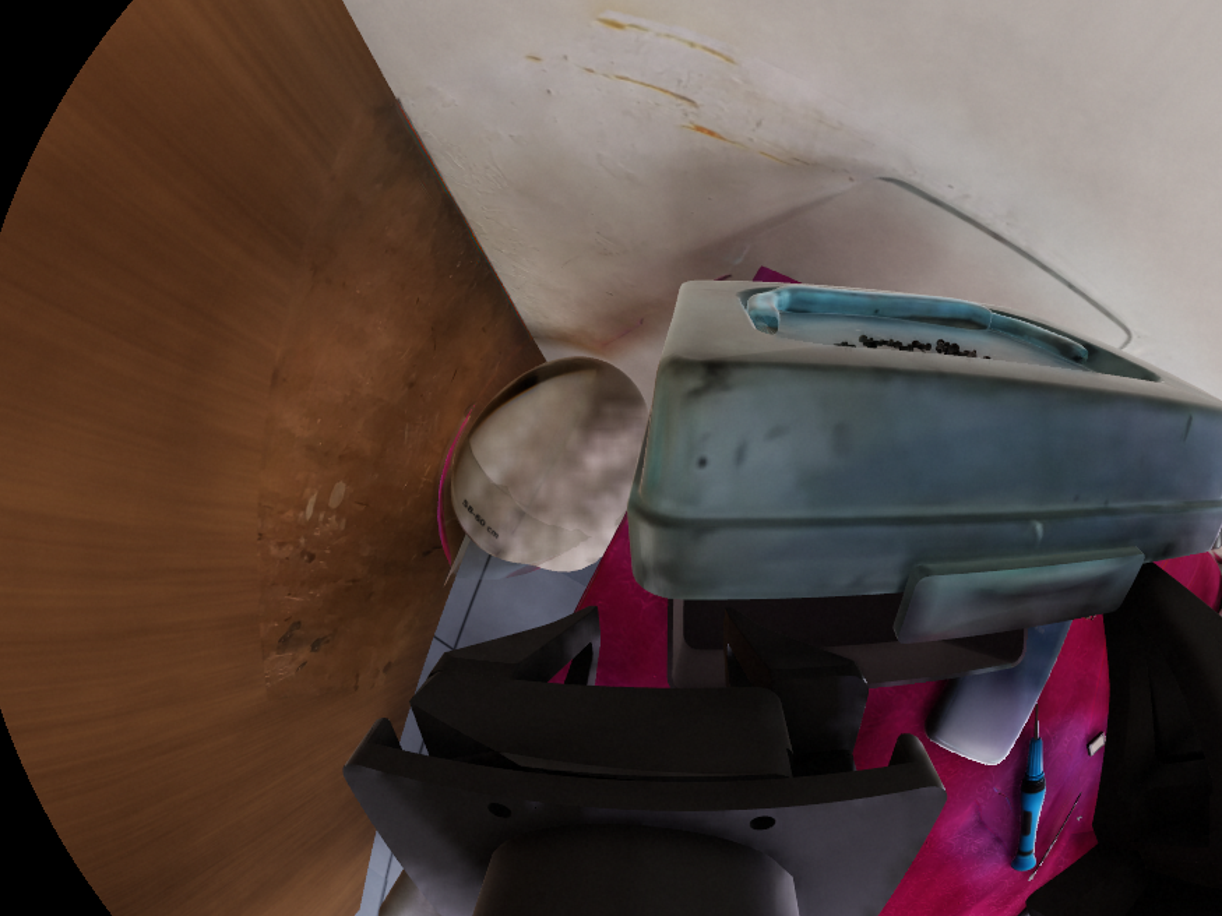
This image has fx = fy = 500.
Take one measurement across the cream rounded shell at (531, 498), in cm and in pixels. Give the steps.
Physical size ≈ 22.9 cm
Opposite edges: (514, 576), (565, 357)
Apparent size = √((565 − 514)² + (576 − 357)²) = 225 px
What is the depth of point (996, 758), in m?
0.213
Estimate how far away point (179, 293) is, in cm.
14.6
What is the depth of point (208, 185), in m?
0.134
